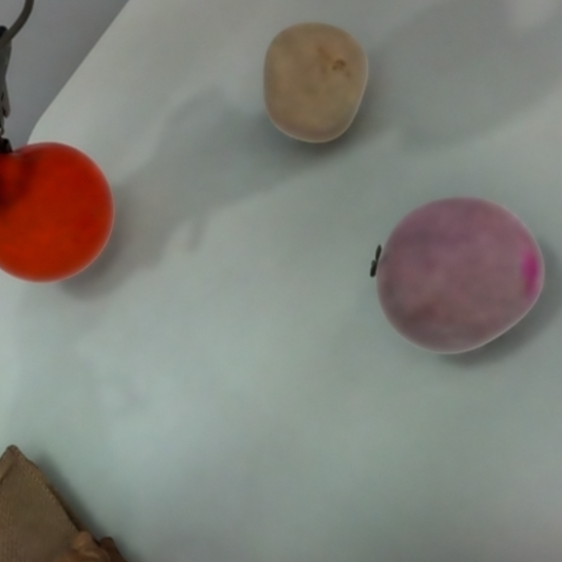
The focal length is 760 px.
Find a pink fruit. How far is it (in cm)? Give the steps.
Position in the image: (470, 260)
Opposite edges: (388, 323), (523, 222)
Apparent span = √((523 - 388)² + (323 - 222)²) = 169 px
Real span ≈ 6.6 cm
Depth = focal length × real span / apparent span = 760 × 6.6 / 169 = 29.7 cm
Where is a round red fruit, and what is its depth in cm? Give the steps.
Position in the image: (50, 216)
Opposite edges: (44, 142), (44, 283)
Apparent span = 283 - 142 = 141 px
Real span ≈ 8.1 cm
Depth = focal length × real span / apparent span = 760 × 8.1 / 141 = 43.7 cm
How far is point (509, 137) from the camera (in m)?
0.37
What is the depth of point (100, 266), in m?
0.49
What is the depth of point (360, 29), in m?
0.46
